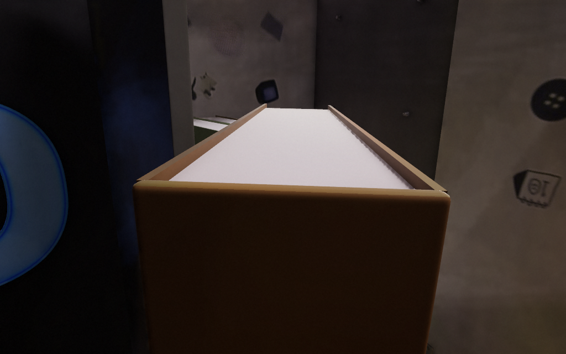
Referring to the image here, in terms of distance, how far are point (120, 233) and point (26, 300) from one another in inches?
9.83

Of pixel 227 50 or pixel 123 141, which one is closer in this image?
pixel 123 141

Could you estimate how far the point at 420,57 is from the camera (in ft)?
1.579

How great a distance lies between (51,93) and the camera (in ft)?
1.779

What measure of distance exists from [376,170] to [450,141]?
0.429m

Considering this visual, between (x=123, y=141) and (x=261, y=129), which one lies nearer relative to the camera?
(x=261, y=129)

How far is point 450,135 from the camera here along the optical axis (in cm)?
43.5

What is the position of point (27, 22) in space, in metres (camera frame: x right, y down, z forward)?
(-0.384, -0.232, 0.506)

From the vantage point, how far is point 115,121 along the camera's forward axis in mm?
389

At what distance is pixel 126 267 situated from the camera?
0.491m

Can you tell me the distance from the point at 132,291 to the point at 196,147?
0.477 meters

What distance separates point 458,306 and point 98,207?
1.991 feet

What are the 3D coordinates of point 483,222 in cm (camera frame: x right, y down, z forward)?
(24.2, 5.5, 40.5)

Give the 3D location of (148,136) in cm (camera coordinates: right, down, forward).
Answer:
(-11.0, -3.3, 27.5)

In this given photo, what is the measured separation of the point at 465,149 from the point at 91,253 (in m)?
0.636

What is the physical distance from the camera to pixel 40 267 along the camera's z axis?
583 millimetres

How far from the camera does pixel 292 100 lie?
650 mm

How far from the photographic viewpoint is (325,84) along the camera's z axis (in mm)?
647

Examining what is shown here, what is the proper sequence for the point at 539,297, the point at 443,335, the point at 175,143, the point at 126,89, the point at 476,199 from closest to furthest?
the point at 175,143 → the point at 126,89 → the point at 539,297 → the point at 476,199 → the point at 443,335

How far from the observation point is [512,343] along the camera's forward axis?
0.387 meters

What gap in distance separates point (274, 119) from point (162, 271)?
101 millimetres

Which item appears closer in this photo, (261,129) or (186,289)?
(186,289)

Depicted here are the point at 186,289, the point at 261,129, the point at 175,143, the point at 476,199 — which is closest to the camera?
the point at 186,289
